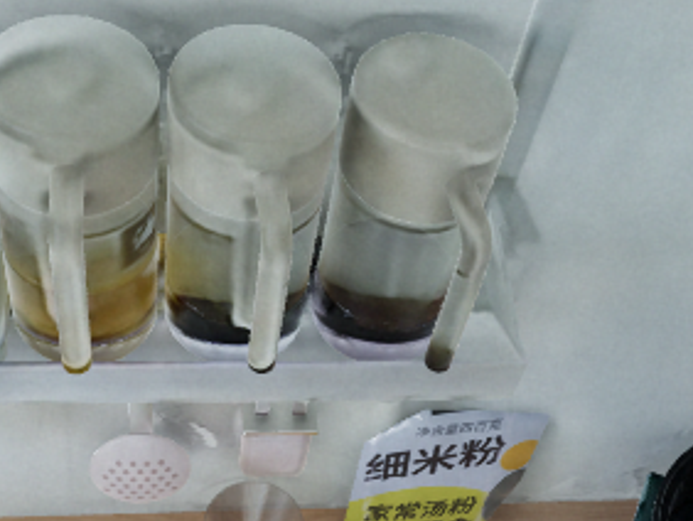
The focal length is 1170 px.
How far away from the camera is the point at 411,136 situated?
51.3cm

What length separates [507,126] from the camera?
0.527m

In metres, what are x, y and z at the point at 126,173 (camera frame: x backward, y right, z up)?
(-0.517, -0.096, 0.038)

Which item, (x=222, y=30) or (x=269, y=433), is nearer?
(x=222, y=30)

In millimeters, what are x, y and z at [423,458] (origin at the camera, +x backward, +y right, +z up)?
(-898, 60, -154)

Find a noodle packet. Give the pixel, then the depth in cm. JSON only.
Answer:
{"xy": [473, 455], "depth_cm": 90.1}

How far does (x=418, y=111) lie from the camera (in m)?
0.523

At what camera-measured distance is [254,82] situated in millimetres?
520

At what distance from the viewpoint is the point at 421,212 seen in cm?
54.4

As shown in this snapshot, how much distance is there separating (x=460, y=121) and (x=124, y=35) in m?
0.154

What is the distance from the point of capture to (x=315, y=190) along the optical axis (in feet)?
1.789

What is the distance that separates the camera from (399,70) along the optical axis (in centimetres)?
53.8

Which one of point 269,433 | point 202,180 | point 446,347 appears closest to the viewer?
point 202,180

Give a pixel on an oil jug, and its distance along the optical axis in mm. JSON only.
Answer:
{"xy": [414, 210], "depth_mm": 542}

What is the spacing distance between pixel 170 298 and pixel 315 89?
15.6 cm

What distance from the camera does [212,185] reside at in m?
0.523

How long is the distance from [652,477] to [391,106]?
1.715 ft

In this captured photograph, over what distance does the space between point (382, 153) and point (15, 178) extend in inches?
6.28
